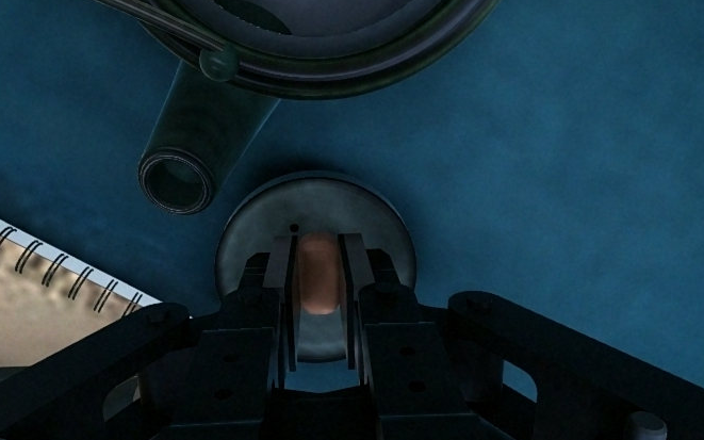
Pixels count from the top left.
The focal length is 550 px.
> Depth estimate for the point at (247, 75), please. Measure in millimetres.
Approximately 90mm.
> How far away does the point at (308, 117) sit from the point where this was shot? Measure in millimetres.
Approximately 160mm.
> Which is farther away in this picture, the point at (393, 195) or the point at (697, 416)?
The point at (393, 195).
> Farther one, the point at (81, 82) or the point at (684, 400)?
The point at (81, 82).
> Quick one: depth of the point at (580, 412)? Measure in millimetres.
Approximately 89mm.
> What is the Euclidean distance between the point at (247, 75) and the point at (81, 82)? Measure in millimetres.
Approximately 88mm.
